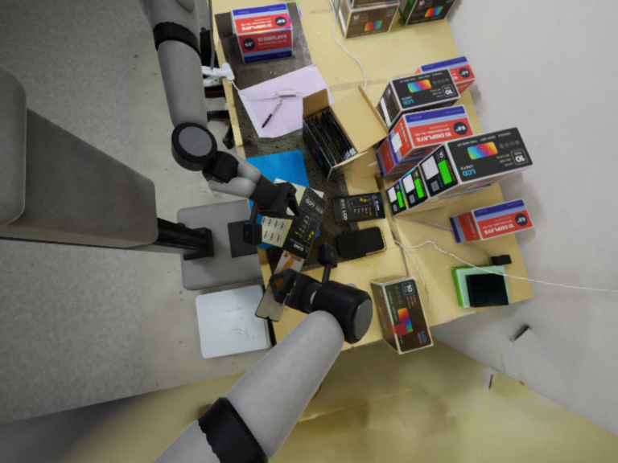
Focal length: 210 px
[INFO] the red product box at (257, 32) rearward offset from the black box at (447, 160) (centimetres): 22.5
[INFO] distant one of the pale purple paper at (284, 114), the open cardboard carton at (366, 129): pale purple paper
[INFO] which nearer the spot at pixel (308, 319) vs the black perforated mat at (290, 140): spot at pixel (308, 319)
